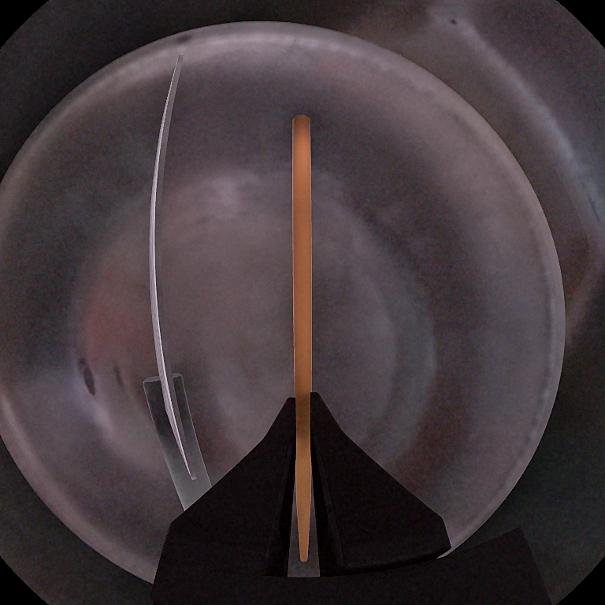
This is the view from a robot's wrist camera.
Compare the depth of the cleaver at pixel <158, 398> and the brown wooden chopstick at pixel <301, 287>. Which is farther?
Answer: The cleaver.
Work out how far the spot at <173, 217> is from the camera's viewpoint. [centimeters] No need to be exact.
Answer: ~14 cm.
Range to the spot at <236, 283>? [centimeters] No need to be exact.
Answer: ~15 cm.
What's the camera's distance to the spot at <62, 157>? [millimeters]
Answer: ~87 mm.
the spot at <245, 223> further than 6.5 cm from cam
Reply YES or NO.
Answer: YES.
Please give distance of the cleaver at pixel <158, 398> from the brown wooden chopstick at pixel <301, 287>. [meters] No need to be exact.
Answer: ~0.10 m.
